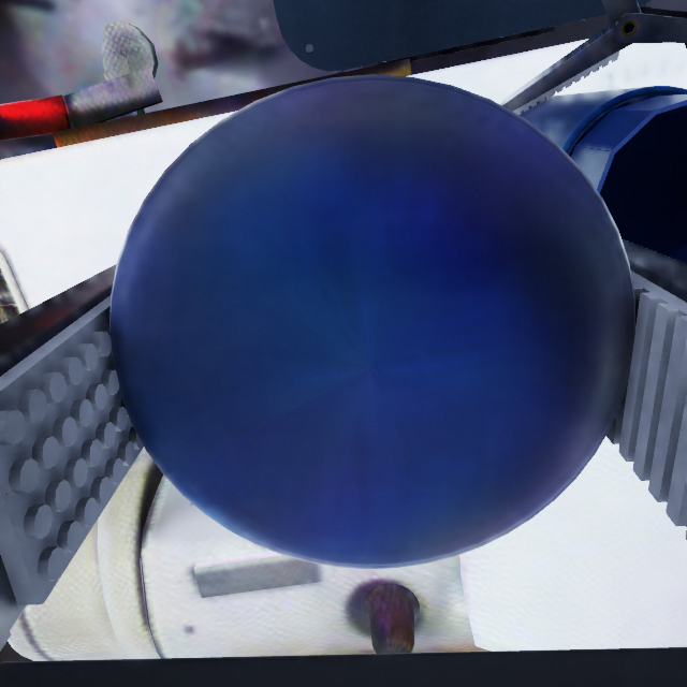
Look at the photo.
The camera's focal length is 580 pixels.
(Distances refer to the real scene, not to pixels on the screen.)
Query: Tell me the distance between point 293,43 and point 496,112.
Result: 82cm.
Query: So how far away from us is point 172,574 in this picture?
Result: 23cm.
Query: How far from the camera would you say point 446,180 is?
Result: 6cm.
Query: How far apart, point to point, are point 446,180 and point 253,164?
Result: 2cm.
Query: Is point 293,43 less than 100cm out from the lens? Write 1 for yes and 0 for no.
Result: 1
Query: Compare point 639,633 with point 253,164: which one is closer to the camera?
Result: Point 253,164.
